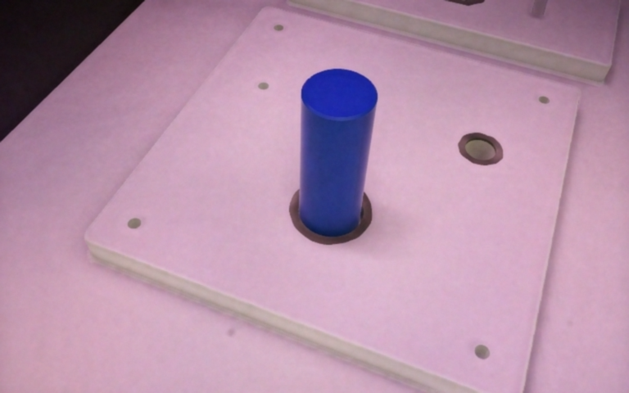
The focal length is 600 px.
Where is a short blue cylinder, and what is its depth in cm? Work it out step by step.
Position in the image: (328, 157)
Edges: (299, 152), (369, 153)
Size in the image = √((369 - 299)² + (153 - 152)²) = 70 px
True size ≈ 1.6 cm
Distance from the camera = focal length × true size / size in the image = 600 × 1.6 / 70 = 13.7 cm
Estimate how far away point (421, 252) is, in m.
0.15
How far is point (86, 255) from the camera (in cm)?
15.8
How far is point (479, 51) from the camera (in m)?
0.21
